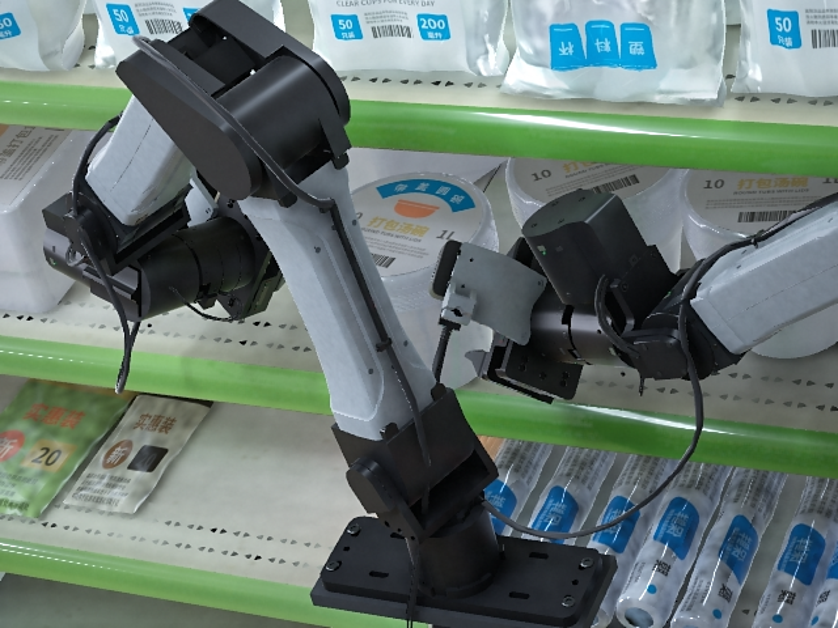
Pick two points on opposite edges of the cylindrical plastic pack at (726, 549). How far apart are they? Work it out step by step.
Real span ≈ 4.3 cm
Edge pixels: (705, 540), (752, 560)
Apparent span = sqrt((752 - 705)^2 + (560 - 540)^2) = 51 px
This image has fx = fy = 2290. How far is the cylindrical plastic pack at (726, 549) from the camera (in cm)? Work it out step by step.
Depth = focal length * real span / apparent span = 2290 * 4.3 / 51 = 193.1 cm
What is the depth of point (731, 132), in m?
1.53
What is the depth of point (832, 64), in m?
1.50
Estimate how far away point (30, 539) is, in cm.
220.8
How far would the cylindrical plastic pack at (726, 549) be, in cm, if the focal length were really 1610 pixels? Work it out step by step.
Depth = focal length * real span / apparent span = 1610 * 4.3 / 51 = 135.7 cm
